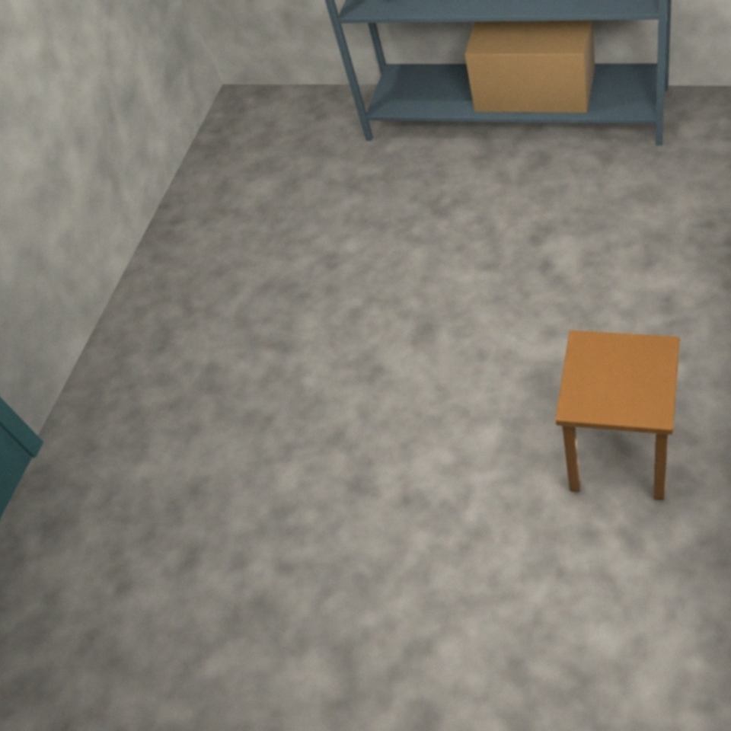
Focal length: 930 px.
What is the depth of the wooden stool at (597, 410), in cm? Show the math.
Physical size ≈ 32.2 cm
Edges: (556, 407), (673, 418)
Size in pixels = √((673 - 556)² + (418 - 407)²) = 118 px
Distance from the camera = focal length · physical size / size in pixels = 930 · 32.2 / 118 = 253.8 cm
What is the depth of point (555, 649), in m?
2.655
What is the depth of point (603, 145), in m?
3.876
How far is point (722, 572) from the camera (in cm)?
272.1
